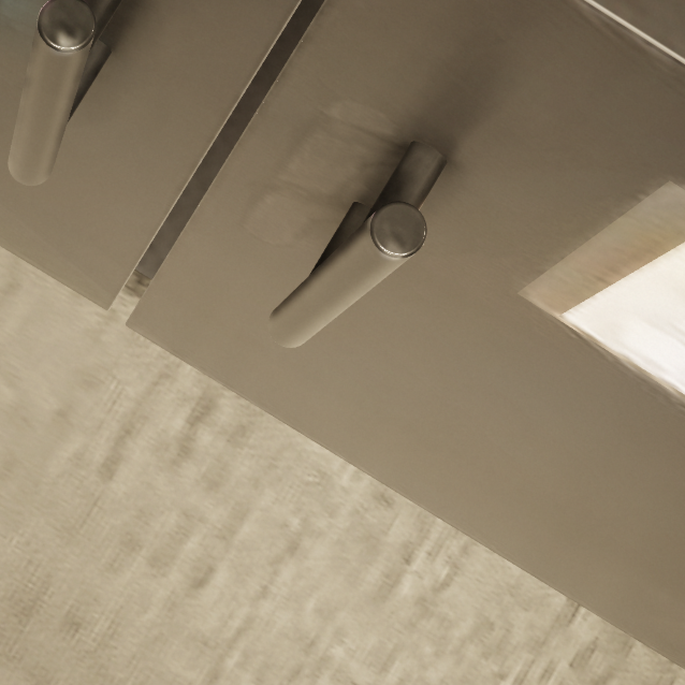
If you measured straight from pixel (609, 676) to pixel (664, 435) with a ruler, what would you get in millimeters?
458
the depth at pixel (181, 476) in millimeters?
1091
What's the distance to pixel (664, 435) from the camera position in millimeters?
671
